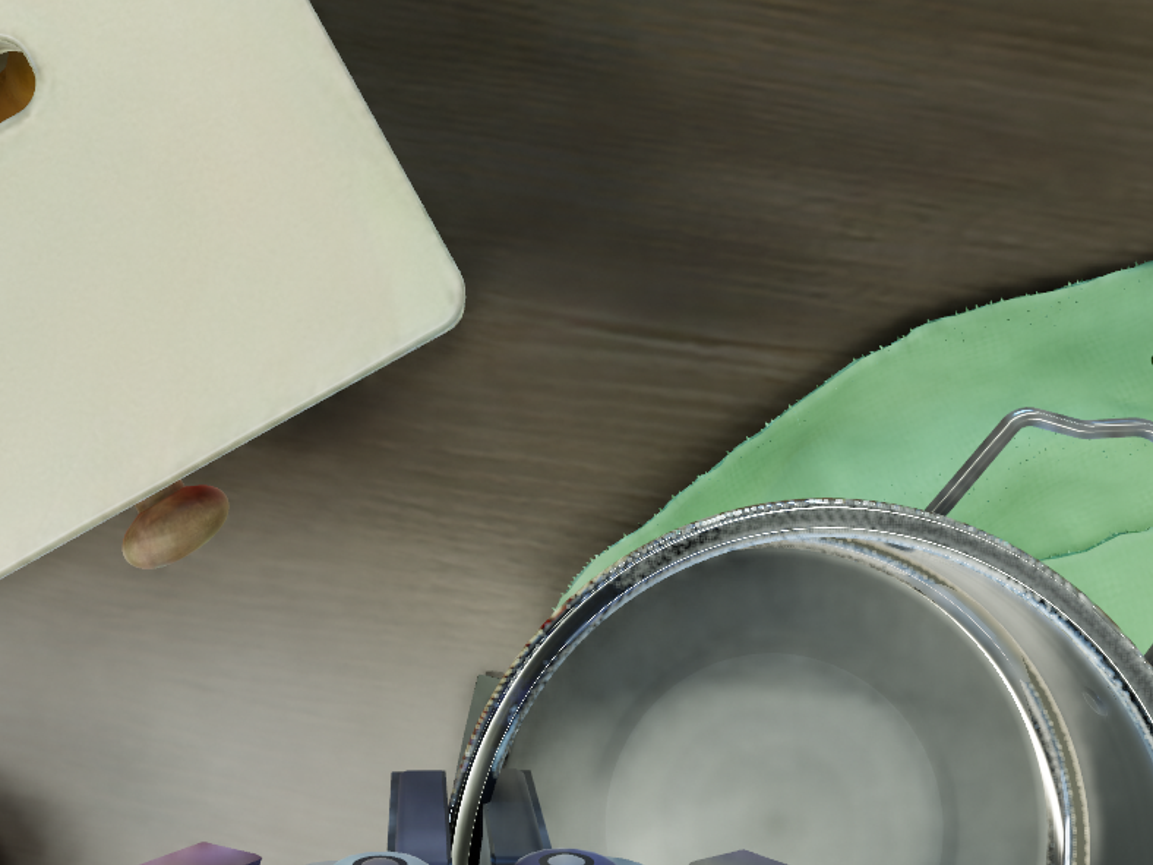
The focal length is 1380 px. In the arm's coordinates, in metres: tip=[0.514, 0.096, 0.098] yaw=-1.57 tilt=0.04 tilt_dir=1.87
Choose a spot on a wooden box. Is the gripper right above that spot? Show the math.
Wooden box: at (54, 371)
Where the gripper would land: (465, 631)
Error right in the picture ≈ -0.067 m
Error up in the picture ≈ 0.064 m
Picture right, in the arm's axes = (cos(yaw), sin(yaw)) = (cos(-1.57), sin(-1.57)) = (0.001, -1.000)
Picture up, in the arm's axes = (-sin(yaw), cos(yaw)) = (1.000, 0.001)
Move = error right × picture right + error up × picture up = -0.067 × (0.001, -1.000) + 0.064 × (1.000, 0.001) = (0.064, 0.067) m
New position = tip + move = (0.514, 0.096) + (0.064, 0.067) = (0.578, 0.163) m
Length of the move = √(0.064² + 0.067²) = 0.093 m
Lined up (within 0.02 m)? 0.093 ≥ 0.02, so no
